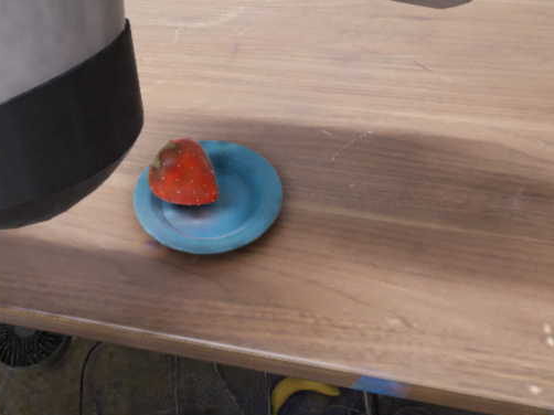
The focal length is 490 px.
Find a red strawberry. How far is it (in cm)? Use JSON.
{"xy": [178, 169], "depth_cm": 30.1}
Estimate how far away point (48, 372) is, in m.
1.200
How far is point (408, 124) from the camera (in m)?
0.369
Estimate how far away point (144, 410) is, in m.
1.140
